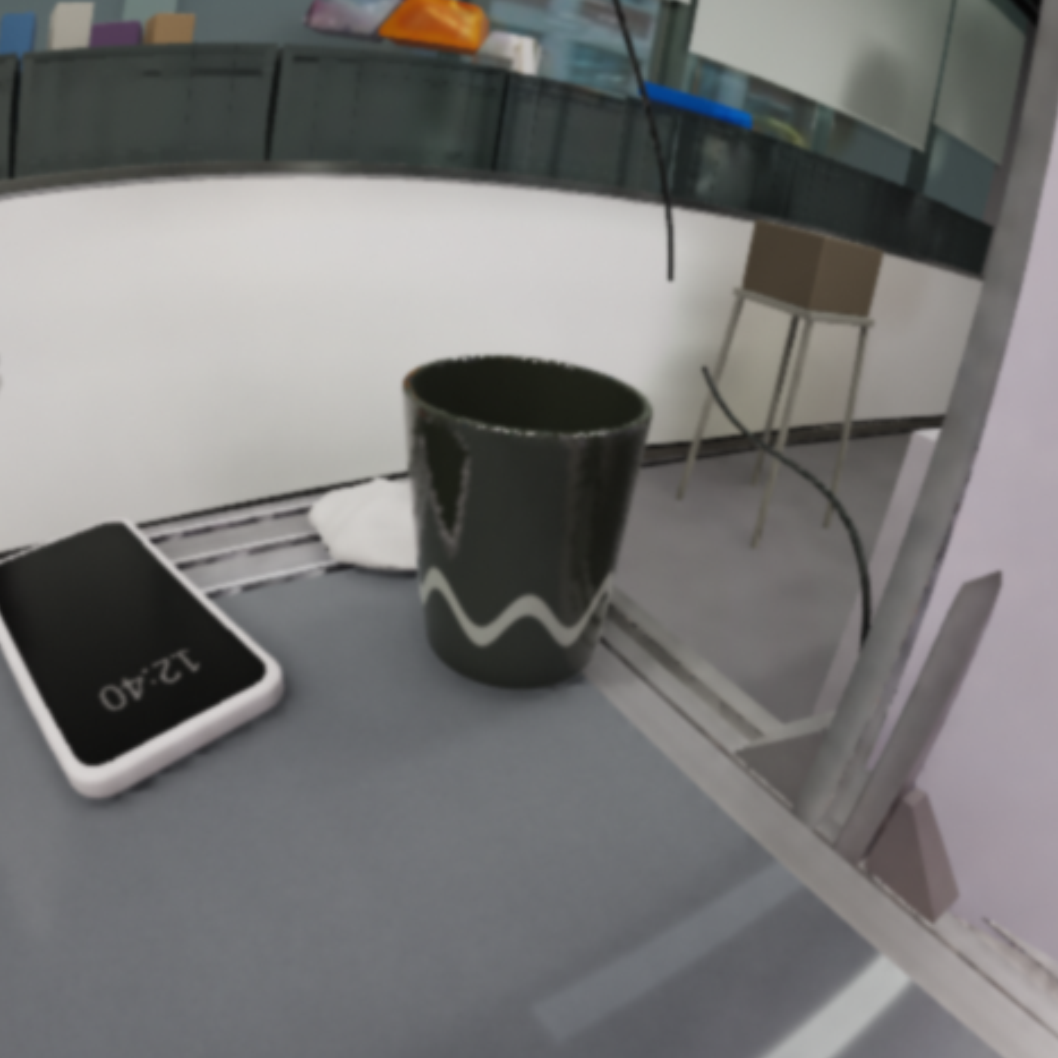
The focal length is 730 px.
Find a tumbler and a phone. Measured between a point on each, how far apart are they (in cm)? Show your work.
Tumbler: at (485, 472), depth ≈ 19.8 cm
Phone: at (87, 628), depth ≈ 21.4 cm
Gap across the image ≈ 16.4 cm
Depth gap = 21.4 - 19.8 = 1.6 cm
Distance = √(gap across the image² + depth gap²) = √(16.4² + 1.6²) = 16.5 cm
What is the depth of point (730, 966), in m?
0.167
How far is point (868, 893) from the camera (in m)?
0.196
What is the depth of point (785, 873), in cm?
19.6
